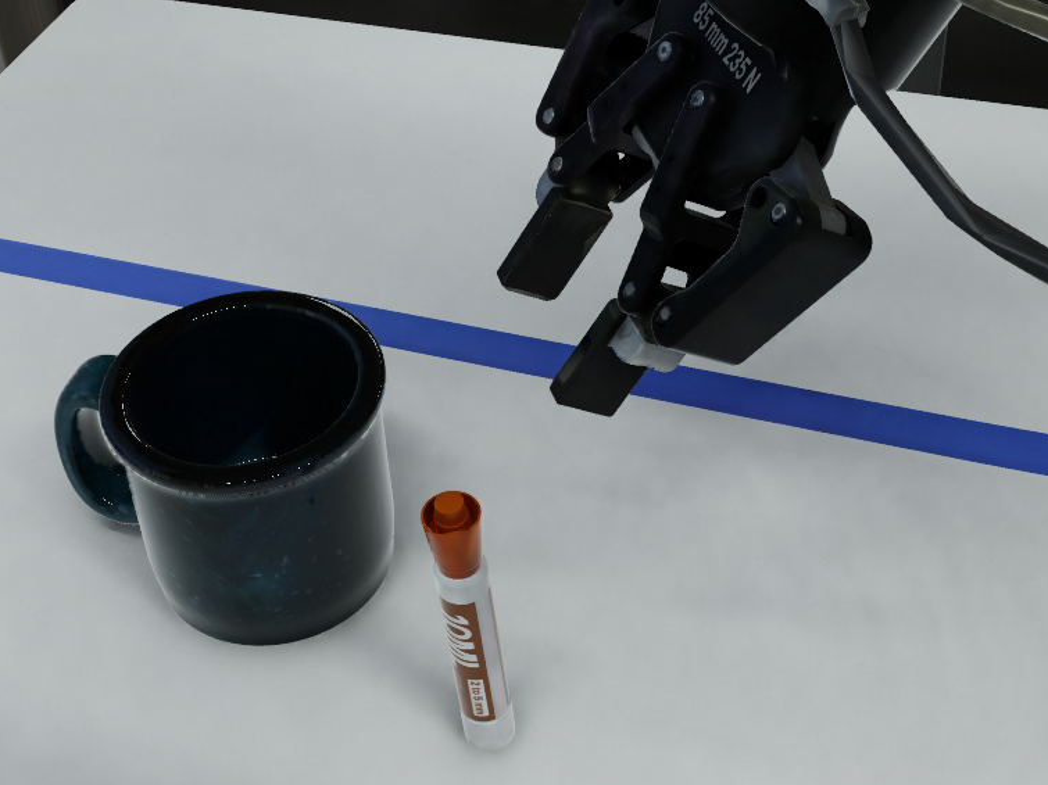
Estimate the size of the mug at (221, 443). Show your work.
Actual size ≈ 12.9 cm
Edge pixels: (213, 296), (234, 643)
Size in pixels = √((234 − 213)² + (643 − 296)²) = 348 px
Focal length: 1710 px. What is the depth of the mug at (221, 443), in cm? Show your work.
Distance = focal length × actual size ÷ size in pixels = 1710 × 12.9 ÷ 348 = 63.4 cm
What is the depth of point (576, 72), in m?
0.530
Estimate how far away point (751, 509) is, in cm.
66.8
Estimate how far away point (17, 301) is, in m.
0.812
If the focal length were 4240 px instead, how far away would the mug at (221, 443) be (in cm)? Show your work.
Distance = focal length × actual size ÷ size in pixels = 4240 × 12.9 ÷ 348 = 157.2 cm
